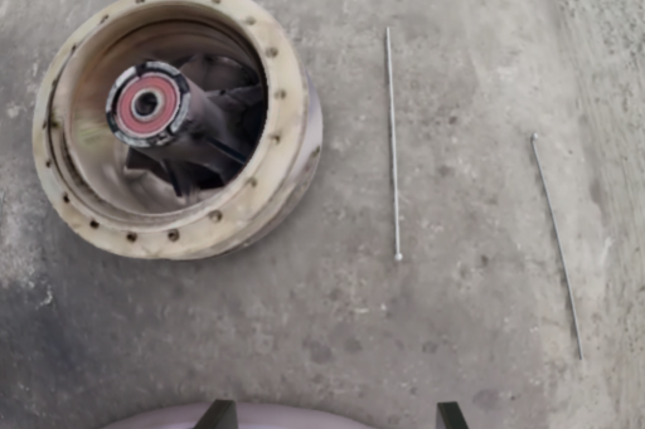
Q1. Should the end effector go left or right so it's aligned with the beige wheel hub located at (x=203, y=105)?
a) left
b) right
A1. a

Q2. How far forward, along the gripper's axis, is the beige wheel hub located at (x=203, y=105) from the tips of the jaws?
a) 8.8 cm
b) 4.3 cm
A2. a

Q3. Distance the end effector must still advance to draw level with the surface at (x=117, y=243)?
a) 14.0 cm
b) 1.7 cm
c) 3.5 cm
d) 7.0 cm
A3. d

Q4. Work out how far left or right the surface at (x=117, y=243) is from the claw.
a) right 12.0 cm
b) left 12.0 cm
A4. b

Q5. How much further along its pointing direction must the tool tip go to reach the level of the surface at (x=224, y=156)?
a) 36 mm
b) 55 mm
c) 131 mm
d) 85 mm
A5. c

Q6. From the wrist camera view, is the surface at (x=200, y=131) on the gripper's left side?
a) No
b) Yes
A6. b

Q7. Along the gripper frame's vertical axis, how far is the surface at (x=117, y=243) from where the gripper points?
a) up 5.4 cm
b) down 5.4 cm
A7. a

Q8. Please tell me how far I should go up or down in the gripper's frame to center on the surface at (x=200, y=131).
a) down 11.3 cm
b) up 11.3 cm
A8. b

